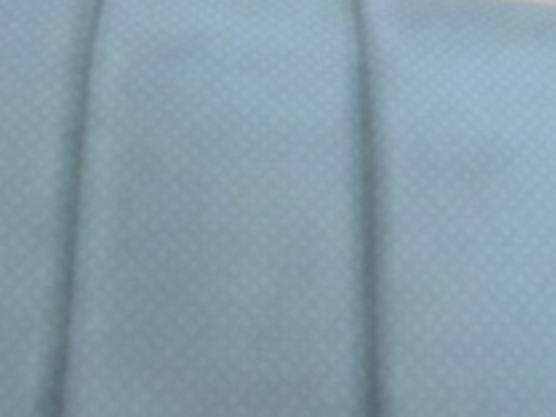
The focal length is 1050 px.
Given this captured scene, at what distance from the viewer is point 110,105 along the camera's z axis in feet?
0.301

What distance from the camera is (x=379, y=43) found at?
0.098 meters

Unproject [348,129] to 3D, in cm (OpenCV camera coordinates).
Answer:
(0.6, -0.7, 9.1)

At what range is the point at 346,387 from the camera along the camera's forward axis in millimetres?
78

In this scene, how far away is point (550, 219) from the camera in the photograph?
0.087 metres

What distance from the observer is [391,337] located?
80 mm

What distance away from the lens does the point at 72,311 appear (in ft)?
0.268

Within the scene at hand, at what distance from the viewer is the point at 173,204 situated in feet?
0.282

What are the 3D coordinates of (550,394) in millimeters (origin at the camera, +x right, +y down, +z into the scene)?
(20, 14, 78)

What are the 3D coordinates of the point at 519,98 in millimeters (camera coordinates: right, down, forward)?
(21, -10, 95)

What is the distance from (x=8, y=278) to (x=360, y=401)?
0.095ft

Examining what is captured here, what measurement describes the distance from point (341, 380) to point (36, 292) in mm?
25

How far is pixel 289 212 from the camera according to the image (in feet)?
0.282

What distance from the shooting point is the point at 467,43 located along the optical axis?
0.100m
